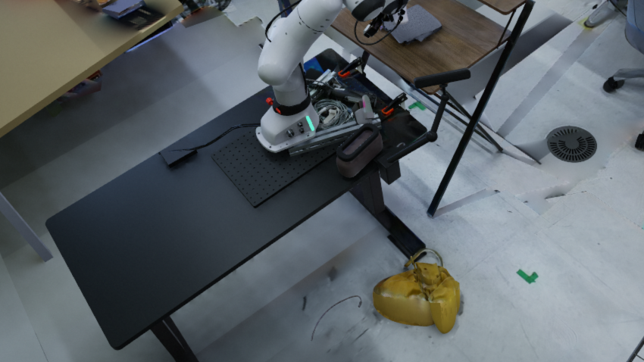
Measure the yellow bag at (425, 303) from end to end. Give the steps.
Physical size ≈ 29.3 cm
Endpoints: (400, 273), (448, 332)
Size in pixels = √((448 - 400)² + (332 - 273)²) = 76 px
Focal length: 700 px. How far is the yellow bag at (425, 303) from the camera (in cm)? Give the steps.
Distance = focal length × physical size / size in pixels = 700 × 29.3 / 76 = 269.9 cm
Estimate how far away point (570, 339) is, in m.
2.610
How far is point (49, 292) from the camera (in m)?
3.044
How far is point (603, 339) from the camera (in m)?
2.594
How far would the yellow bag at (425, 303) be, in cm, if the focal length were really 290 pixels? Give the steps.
Distance = focal length × physical size / size in pixels = 290 × 29.3 / 76 = 111.8 cm
